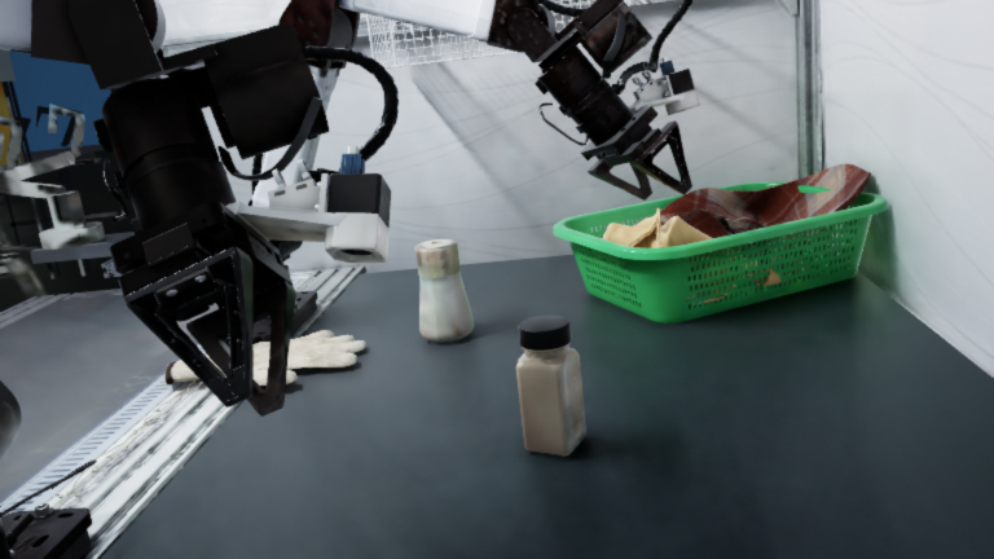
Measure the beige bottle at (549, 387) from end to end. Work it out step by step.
Real size ≈ 8.8 cm
Edges: (546, 350), (556, 455)
Size in pixels = √((556 - 546)² + (455 - 350)²) = 105 px
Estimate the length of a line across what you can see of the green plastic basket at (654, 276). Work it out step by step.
Real size ≈ 35.7 cm
Edges: (582, 277), (870, 221)
Size in pixels = √((870 - 582)² + (277 - 221)²) = 293 px
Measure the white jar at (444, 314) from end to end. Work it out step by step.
Real size ≈ 7.7 cm
Edges: (438, 277), (449, 341)
Size in pixels = √((449 - 438)² + (341 - 277)²) = 65 px
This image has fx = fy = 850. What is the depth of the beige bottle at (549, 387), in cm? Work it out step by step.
Distance = focal length × real size / size in pixels = 850 × 8.8 / 105 = 71.2 cm
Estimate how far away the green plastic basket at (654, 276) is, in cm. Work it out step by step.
Distance = focal length × real size / size in pixels = 850 × 35.7 / 293 = 103.6 cm
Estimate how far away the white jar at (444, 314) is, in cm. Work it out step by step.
Distance = focal length × real size / size in pixels = 850 × 7.7 / 65 = 100.7 cm
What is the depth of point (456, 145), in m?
1.382
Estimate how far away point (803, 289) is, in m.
1.039
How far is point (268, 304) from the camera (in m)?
0.521
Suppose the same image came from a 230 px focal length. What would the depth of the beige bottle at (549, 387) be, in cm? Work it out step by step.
Distance = focal length × real size / size in pixels = 230 × 8.8 / 105 = 19.3 cm
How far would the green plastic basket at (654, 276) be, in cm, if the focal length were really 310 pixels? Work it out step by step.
Distance = focal length × real size / size in pixels = 310 × 35.7 / 293 = 37.8 cm
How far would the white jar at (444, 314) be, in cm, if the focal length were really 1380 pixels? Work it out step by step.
Distance = focal length × real size / size in pixels = 1380 × 7.7 / 65 = 163.5 cm
